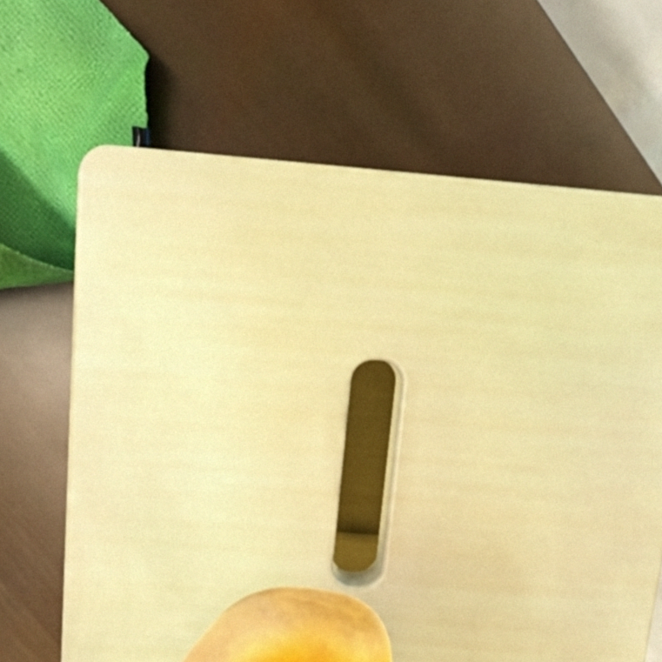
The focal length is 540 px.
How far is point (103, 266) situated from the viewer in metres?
0.126

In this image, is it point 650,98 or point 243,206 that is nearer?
point 243,206

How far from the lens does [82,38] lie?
232mm

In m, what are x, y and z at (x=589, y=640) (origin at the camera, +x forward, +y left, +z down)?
(0.133, -0.066, 0.080)

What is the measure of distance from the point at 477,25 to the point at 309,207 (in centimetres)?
16.2

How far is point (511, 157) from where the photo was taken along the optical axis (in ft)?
0.799

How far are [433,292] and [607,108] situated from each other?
16.9 centimetres

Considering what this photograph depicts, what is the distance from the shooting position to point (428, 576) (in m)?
0.131

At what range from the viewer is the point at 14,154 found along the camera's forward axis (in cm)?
23.0

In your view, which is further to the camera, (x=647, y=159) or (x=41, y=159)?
(x=647, y=159)

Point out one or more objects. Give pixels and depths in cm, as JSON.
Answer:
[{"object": "wooden box", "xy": [284, 434], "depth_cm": 12.9}]

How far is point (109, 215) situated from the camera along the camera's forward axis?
126 mm

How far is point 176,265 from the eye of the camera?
0.417 ft

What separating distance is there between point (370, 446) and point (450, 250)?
0.390ft

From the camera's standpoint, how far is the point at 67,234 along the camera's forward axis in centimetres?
23.1

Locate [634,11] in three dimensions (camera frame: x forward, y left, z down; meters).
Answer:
(0.965, -0.488, -0.506)

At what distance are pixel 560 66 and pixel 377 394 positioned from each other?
157 millimetres

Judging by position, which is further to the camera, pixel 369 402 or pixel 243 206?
pixel 369 402
